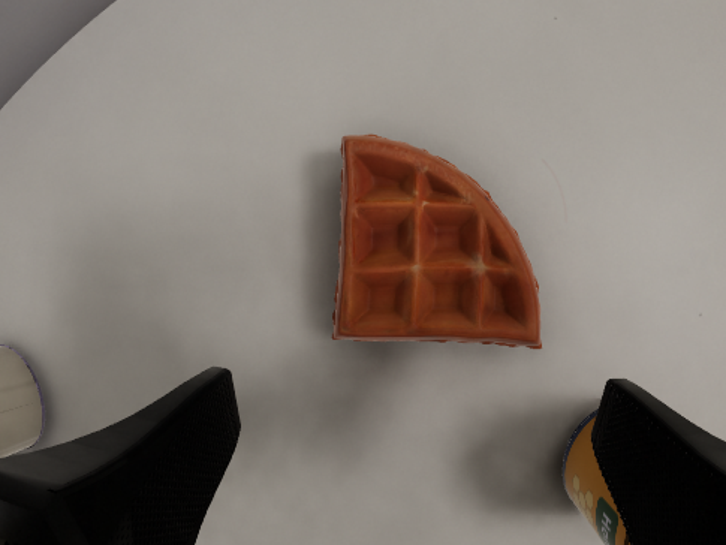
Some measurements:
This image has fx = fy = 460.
Q1. Ignore everything else; how wide is the reddish brown waffle, in cm? A rough figure will do. Number only.
A1. 7

